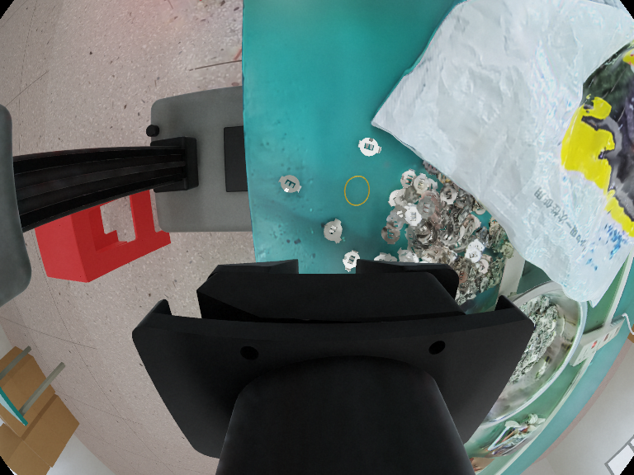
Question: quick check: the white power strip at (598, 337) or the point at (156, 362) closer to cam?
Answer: The point at (156, 362).

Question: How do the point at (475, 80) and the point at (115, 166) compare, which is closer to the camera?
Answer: The point at (475, 80).

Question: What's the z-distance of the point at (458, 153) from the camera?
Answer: 197 mm.

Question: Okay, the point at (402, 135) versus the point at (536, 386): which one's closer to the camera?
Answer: The point at (402, 135).

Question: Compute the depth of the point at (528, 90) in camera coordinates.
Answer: 130 mm.

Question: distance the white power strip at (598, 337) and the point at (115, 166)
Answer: 1052 mm.

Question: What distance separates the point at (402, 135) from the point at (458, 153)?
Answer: 52 mm.

